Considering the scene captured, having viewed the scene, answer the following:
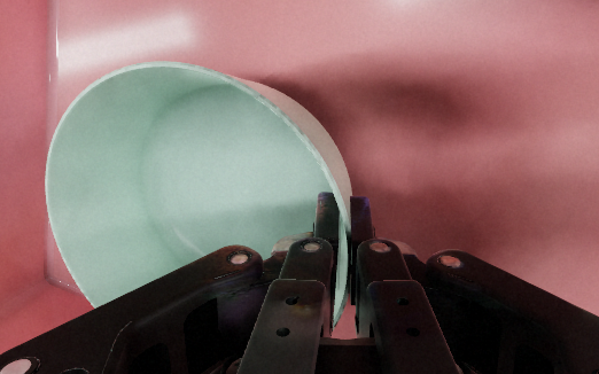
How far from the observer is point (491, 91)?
15.8cm

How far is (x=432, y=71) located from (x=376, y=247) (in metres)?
0.084

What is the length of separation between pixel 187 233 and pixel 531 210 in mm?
155

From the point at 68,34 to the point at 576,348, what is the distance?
0.235m

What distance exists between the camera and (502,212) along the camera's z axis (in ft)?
0.565

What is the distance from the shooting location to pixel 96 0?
0.663 ft

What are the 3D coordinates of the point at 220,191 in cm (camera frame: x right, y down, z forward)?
(-3.5, 0.1, 19.9)

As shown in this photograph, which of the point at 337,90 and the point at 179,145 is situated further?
the point at 179,145

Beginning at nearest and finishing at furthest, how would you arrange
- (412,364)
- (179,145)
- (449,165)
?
(412,364)
(449,165)
(179,145)

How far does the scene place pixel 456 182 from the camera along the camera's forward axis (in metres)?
0.174

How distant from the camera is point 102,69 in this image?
8.41 inches

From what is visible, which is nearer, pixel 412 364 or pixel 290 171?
pixel 412 364

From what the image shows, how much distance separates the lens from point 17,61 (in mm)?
207

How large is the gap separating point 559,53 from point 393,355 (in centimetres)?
13.2

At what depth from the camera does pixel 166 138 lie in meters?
0.198

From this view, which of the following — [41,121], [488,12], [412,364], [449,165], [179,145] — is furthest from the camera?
[41,121]

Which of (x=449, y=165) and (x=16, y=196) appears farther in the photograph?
(x=16, y=196)

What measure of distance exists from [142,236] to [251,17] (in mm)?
109

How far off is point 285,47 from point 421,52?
2.24 inches

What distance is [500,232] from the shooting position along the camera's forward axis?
0.574ft

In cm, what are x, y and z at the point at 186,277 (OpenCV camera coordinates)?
(-2.6, 2.1, 10.5)

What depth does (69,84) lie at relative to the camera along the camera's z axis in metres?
0.223

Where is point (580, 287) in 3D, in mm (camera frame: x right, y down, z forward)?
(117, 42, 171)
